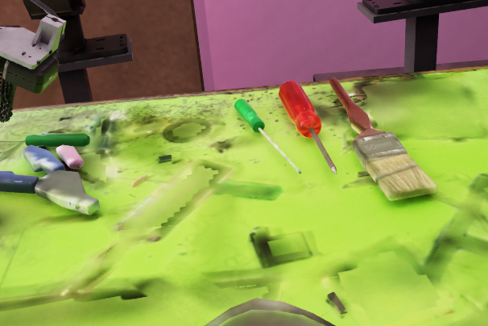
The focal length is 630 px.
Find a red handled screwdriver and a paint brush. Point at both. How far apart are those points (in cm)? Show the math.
Red handled screwdriver: at (295, 105), depth ≈ 76.4 cm
Paint brush: at (385, 146), depth ≈ 69.2 cm
Offset in the image plane ≈ 9.9 cm
Depth offset = 76.4 - 69.2 = 7.2 cm
Total distance = √(offset in the image plane² + depth offset²) = √(9.9² + 7.2²) = 12.2 cm
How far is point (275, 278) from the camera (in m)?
0.55
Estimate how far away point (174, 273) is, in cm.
56.7
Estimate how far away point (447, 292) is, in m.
0.51
